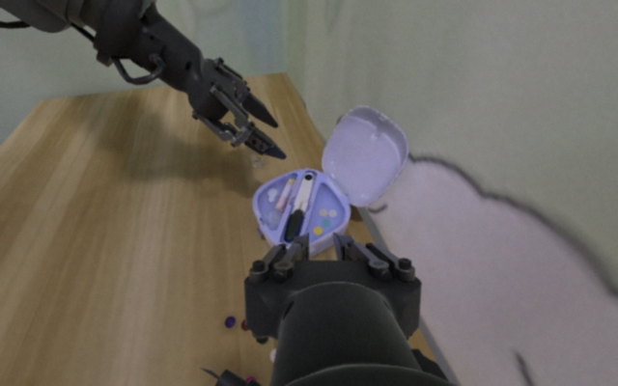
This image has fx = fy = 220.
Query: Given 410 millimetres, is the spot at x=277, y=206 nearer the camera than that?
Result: yes
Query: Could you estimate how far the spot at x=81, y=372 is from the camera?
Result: The camera is 21.7 centimetres from the spot at x=81, y=372.
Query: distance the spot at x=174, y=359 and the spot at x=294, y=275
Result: Close to 20.7 centimetres.
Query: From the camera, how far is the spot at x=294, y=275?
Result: 12.0 centimetres.
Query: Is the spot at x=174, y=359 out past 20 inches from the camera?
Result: no
